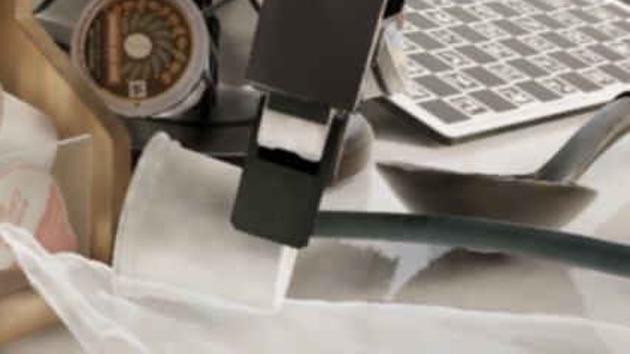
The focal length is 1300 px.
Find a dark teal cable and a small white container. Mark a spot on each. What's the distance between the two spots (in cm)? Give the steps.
Dark teal cable: pixel (344, 226), depth ~ 39.8 cm
Small white container: pixel (224, 260), depth ~ 35.3 cm
Difference across the image ~ 3.9 cm
Depth difference = 39.8 - 35.3 = 4.5 cm
Straight-line distance = sqrt(difference across the image**2 + depth difference**2) = sqrt(3.9**2 + 4.5**2) = 6.0 cm
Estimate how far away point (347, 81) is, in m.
0.294
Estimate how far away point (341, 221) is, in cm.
39.9
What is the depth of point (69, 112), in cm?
37.9
